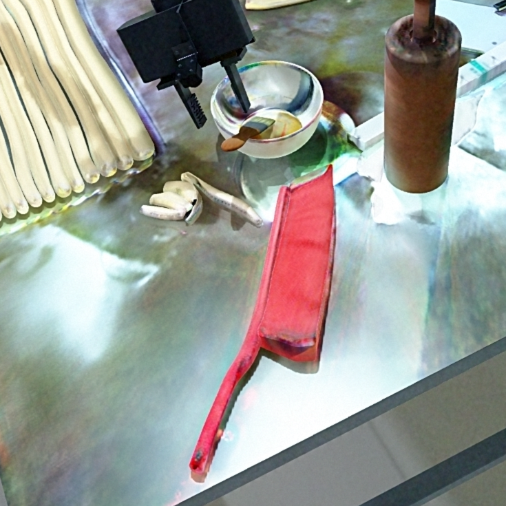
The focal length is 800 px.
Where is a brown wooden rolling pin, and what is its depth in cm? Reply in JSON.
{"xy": [409, 107], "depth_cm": 91.2}
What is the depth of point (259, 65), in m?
1.132
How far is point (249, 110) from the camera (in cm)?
115.3
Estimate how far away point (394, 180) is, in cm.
102.5
